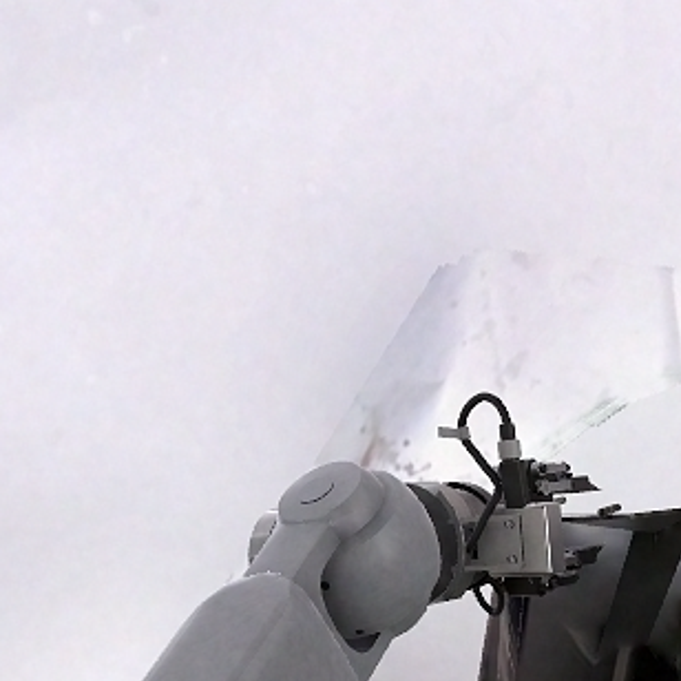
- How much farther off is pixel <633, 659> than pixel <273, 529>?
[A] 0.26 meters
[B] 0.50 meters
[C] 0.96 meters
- A
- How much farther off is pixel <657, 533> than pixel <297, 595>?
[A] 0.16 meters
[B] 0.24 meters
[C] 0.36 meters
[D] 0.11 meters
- C
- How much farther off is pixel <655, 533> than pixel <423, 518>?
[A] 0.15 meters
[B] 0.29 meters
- B
